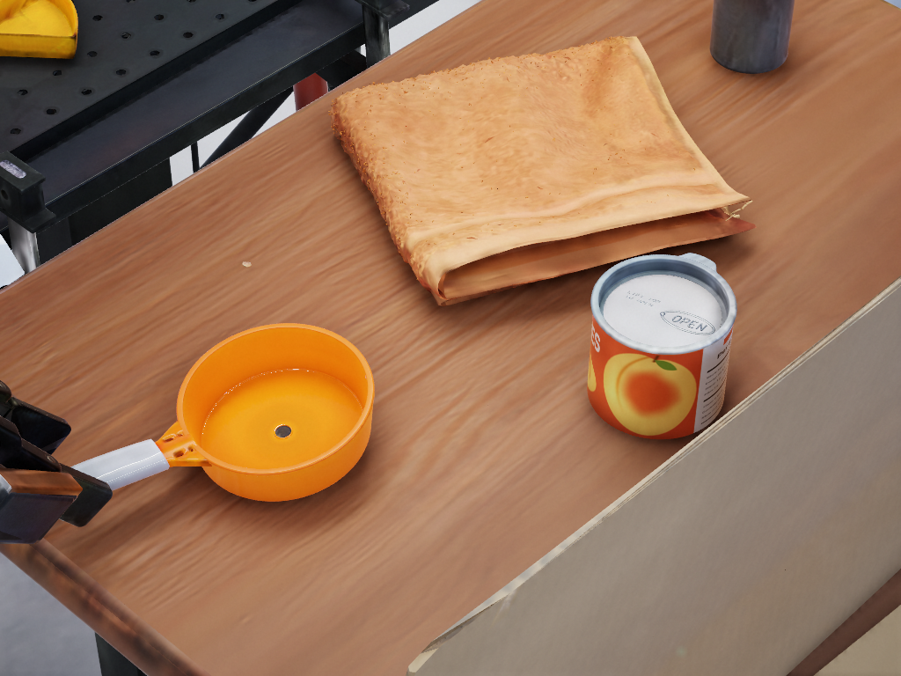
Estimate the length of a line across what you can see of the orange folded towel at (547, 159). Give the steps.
Actual span ≈ 16.9 cm
Edge pixels: (375, 202), (682, 126)
Span in the image = √((682 - 375)² + (202 - 126)²) = 316 px
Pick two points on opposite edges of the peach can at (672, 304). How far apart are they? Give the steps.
Actual span ≈ 6.6 cm
Edge pixels: (591, 308), (736, 301)
Span in the image = √((736 - 591)² + (308 - 301)²) = 145 px
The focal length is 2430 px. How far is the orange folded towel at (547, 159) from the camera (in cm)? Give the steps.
Distance = focal length × actual span / span in the image = 2430 × 16.9 / 316 = 130.0 cm
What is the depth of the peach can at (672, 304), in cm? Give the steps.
Distance = focal length × actual span / span in the image = 2430 × 6.6 / 145 = 110.6 cm
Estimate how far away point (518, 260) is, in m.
1.178
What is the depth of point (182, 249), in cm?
121.2
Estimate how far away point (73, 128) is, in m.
1.353
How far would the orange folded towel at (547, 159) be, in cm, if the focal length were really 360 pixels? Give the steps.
Distance = focal length × actual span / span in the image = 360 × 16.9 / 316 = 19.3 cm
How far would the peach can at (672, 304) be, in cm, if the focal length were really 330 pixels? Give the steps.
Distance = focal length × actual span / span in the image = 330 × 6.6 / 145 = 15.0 cm
